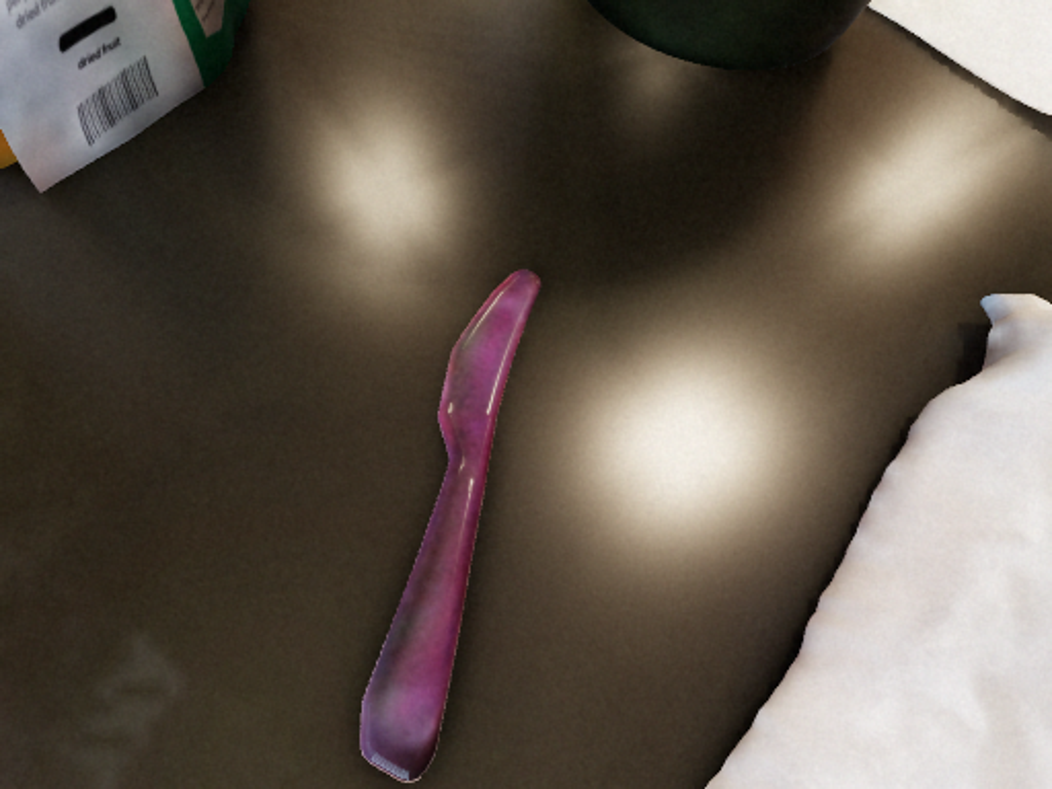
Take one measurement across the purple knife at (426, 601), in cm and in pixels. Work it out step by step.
True size ≈ 16.5 cm
Edge pixels: (388, 774), (497, 288)
Apparent size = sqrt((497 - 388)^2 + (774 - 288)^2) = 498 px
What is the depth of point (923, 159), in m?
0.310
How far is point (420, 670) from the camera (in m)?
0.177
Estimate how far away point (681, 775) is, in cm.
18.1
